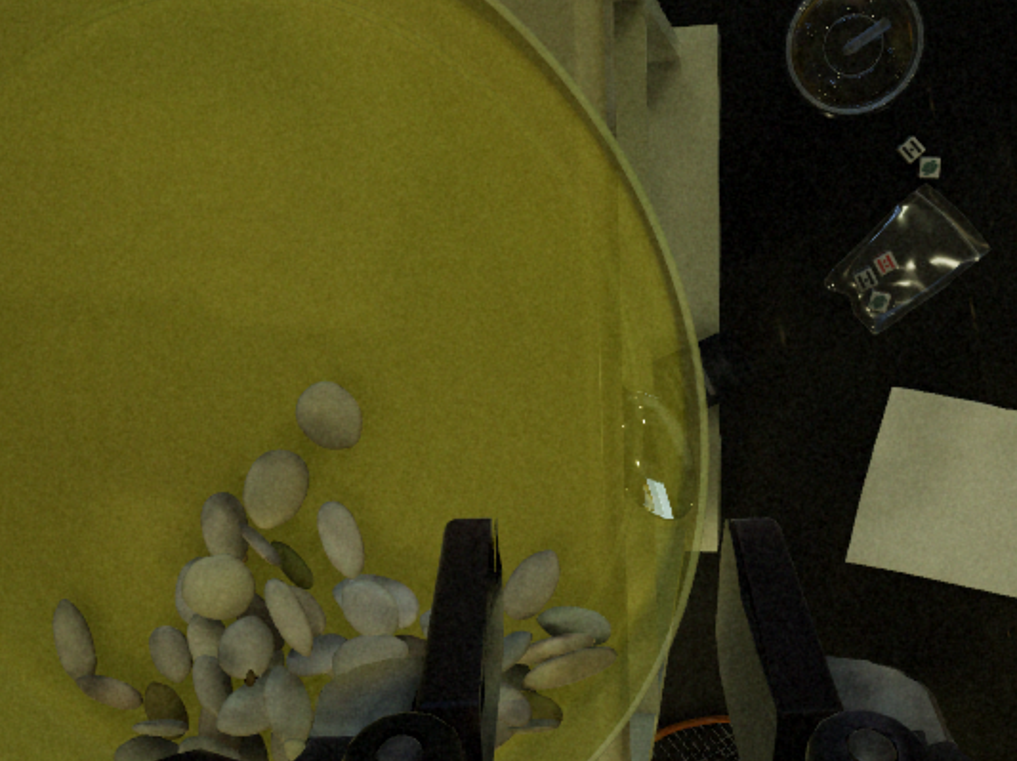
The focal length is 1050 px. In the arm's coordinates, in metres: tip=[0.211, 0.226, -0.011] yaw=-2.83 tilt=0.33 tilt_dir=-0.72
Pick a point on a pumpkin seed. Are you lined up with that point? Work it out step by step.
Pumpkin seed: at (340, 527)
Where the gripper would land: (640, 473)
Offset right in the image ≈ -0.058 m
Offset up in the image ≈ -0.013 m
Image right, in the arm's axes = (cos(yaw), sin(yaw)) = (cos(-2.83), sin(-2.83)) = (-0.952, -0.307)
Image up, in the arm's axes = (-sin(yaw), cos(yaw)) = (0.307, -0.952)
Move = offset right × image right + offset up × image up = -0.058 × (-0.952, -0.307) + (-0.013) × (0.307, -0.952) = (0.051, 0.030) m
New position = tip + move = (0.211, 0.226) + (0.051, 0.030) = (0.262, 0.256) m
Distance to move = √(0.051² + 0.030²) = 0.059 m
Lined up (within 0.02 m)? 0.059 ≥ 0.02, so no
